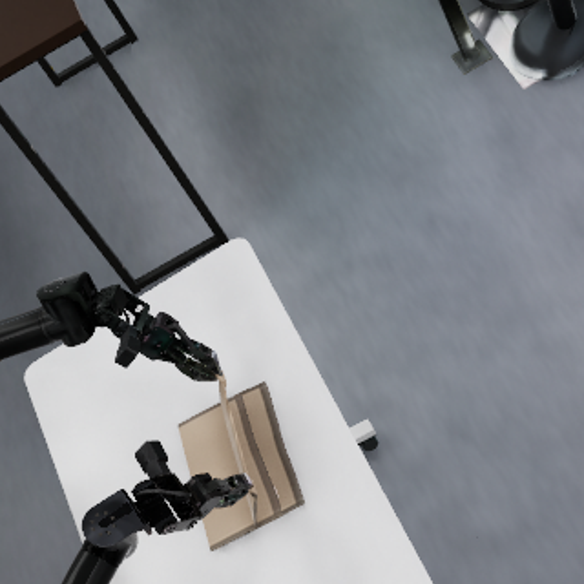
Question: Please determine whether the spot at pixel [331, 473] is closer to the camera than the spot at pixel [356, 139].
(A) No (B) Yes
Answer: (B) Yes

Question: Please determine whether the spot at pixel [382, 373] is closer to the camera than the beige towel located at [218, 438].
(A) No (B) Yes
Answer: (A) No

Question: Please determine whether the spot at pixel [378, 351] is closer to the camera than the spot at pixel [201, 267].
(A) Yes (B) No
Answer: (B) No

